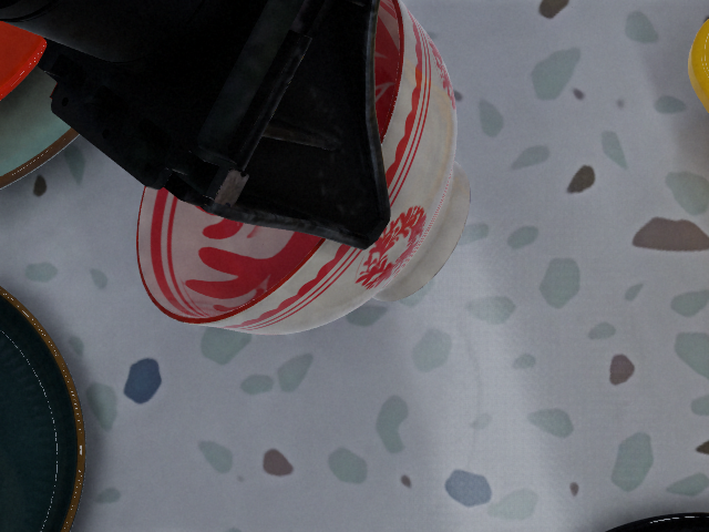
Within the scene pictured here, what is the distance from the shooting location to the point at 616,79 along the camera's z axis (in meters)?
0.978

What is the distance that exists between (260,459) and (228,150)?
26.4 centimetres

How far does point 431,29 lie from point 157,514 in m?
0.194

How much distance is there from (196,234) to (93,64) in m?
0.153

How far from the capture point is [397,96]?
2.522 feet

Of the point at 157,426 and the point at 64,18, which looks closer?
the point at 64,18

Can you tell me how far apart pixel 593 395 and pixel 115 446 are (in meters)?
0.160

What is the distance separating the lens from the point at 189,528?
934 mm

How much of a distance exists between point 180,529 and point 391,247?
0.190m

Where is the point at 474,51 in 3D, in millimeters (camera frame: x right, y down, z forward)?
(42, -74, 982)

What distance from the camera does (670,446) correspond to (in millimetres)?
940

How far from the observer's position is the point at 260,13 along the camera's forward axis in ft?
2.189

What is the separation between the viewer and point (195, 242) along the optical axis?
850 mm

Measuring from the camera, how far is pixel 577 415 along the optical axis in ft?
3.095

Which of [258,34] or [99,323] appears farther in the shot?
[99,323]

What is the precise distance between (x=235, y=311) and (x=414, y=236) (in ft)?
0.178

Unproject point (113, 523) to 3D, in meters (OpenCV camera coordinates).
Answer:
(-0.079, 0.085, 0.934)

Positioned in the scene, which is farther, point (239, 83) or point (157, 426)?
point (157, 426)

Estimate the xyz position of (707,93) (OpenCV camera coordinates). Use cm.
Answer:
(11.3, -5.5, 91.1)

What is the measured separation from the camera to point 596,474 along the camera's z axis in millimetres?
937

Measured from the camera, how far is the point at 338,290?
2.570 ft
